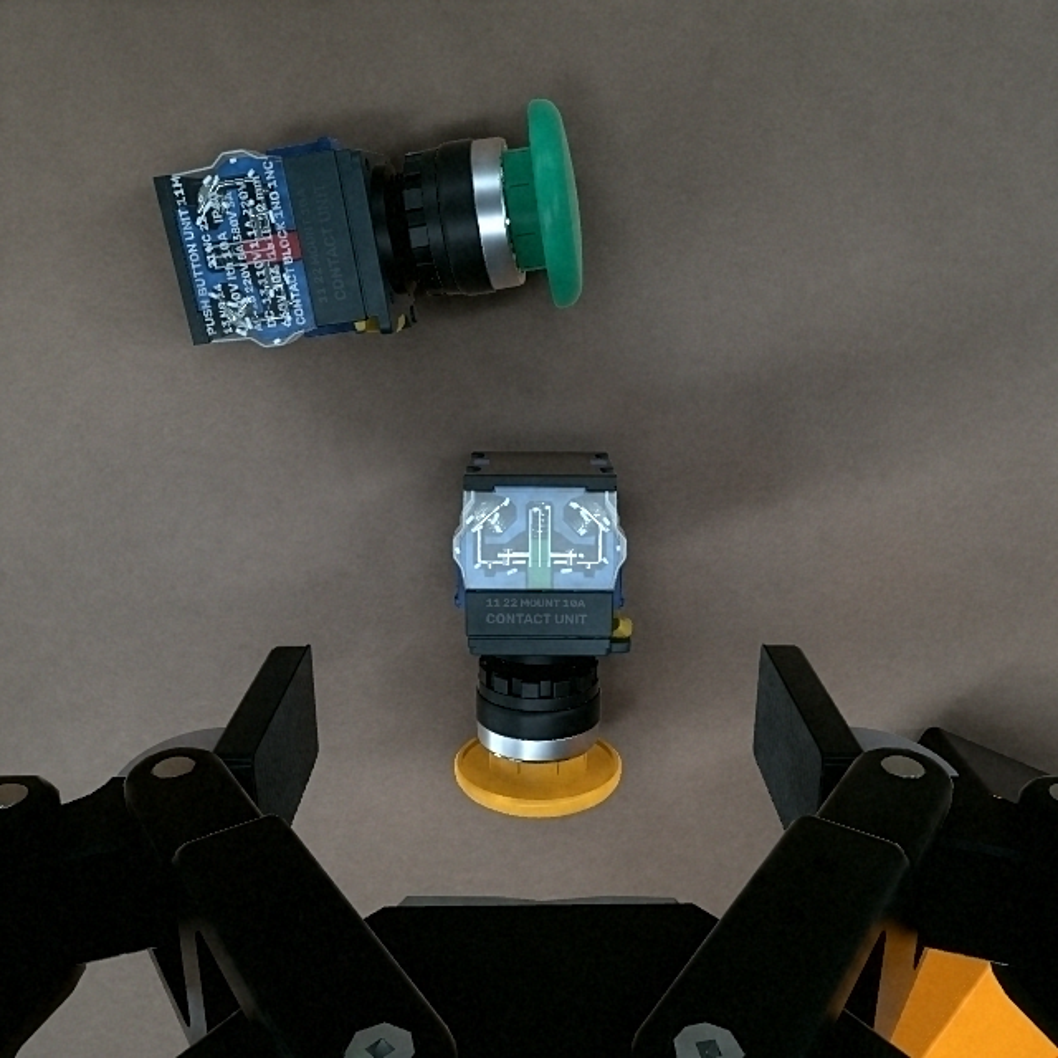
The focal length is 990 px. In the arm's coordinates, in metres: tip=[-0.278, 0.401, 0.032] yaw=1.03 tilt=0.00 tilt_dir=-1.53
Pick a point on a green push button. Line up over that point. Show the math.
Green push button: pixel (268, 270)
Going straight down, the gripper lands at: (534, 596)
Offset right in the picture: about -0.052 m
Offset up in the picture: about 0.068 m
Picture right, in the arm's axes = (cos(yaw), sin(yaw)) = (cos(1.03), sin(1.03)) = (0.515, 0.857)
Picture up, in the arm's axes = (-sin(yaw), cos(yaw)) = (-0.857, 0.515)
Move = offset right * picture right + offset up * picture up = -0.052 * (0.515, 0.857) + 0.068 * (-0.857, 0.515) = (-0.085, -0.010) m
Goal = tip + move = (-0.278, 0.401) + (-0.085, -0.010) = (-0.363, 0.391) m
Length of the move = sqrt((-0.085)^2 + (-0.010)^2) = 0.086 m
Lined up to begin with (within 0.02 m)? 0.086 >= 0.02, so no
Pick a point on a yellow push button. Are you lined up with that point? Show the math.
Yellow push button: pixel (561, 533)
Going straight down, the gripper lands at: (534, 596)
Offset right in the picture: about 0.005 m
Offset up in the picture: about 0.015 m
Picture right, in the arm's axes = (cos(yaw), sin(yaw)) = (cos(1.03), sin(1.03)) = (0.515, 0.857)
Picture up, in the arm's axes = (-sin(yaw), cos(yaw)) = (-0.857, 0.515)
Move = offset right * picture right + offset up * picture up = 0.005 * (0.515, 0.857) + 0.015 * (-0.857, 0.515) = (-0.010, 0.012) m
Goal = tip + move = (-0.278, 0.401) + (-0.010, 0.012) = (-0.288, 0.413) m
Length of the move = sqrt((-0.010)^2 + 0.012^2) = 0.016 m
Lined up (within 0.02 m)? 0.016 < 0.02, so yes
